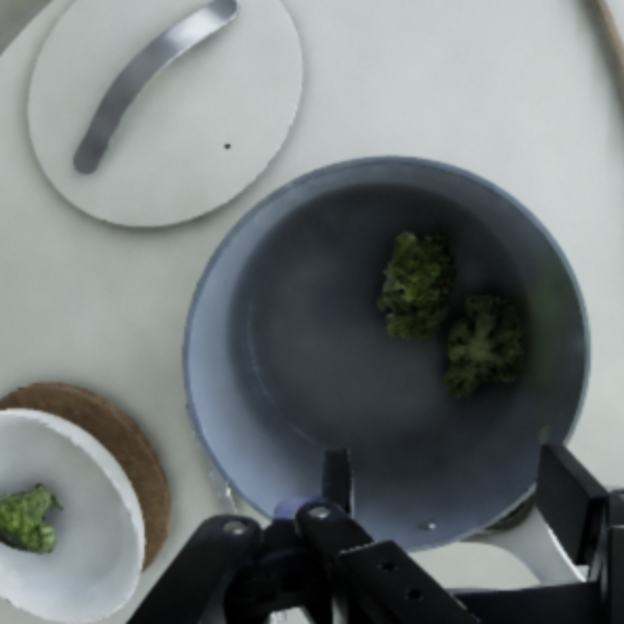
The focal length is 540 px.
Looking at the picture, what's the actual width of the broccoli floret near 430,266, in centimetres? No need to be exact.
Roughly 4 centimetres.
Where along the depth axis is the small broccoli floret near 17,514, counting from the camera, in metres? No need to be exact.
The depth is 0.34 metres.
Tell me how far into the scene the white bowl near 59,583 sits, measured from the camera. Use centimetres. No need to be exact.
Looks like 39 centimetres.
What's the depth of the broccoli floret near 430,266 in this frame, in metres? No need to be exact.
It's roughly 0.30 metres from the lens.
